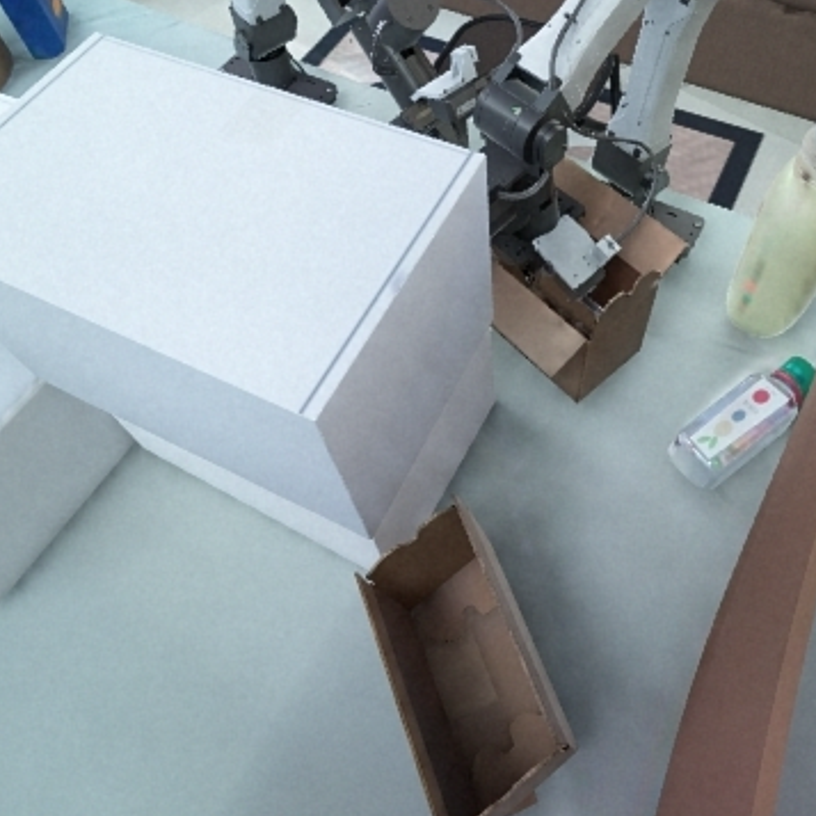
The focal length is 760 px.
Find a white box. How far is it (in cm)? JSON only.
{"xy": [328, 325], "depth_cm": 46.0}
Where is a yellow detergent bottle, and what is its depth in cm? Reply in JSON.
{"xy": [780, 291], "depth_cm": 85.0}
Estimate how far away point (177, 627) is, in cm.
78.9
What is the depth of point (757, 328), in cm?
91.9
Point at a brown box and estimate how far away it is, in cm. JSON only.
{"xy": [453, 714], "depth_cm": 73.1}
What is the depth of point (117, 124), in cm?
56.6
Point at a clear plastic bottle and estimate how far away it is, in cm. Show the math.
Location: (744, 408)
Endpoints: (725, 393), (767, 445)
Apparent size = √((767 − 725)² + (445 − 393)²) = 67 px
Real size ≈ 7.0 cm
Depth = focal length × real size ÷ apparent size = 760 × 7.0 ÷ 67 = 79.4 cm
